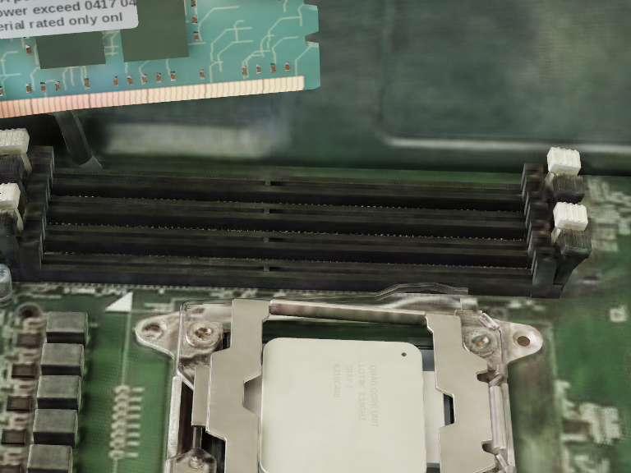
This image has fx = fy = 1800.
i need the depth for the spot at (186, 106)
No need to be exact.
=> 49 centimetres
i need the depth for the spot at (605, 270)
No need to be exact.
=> 48 centimetres
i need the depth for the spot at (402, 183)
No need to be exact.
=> 49 centimetres
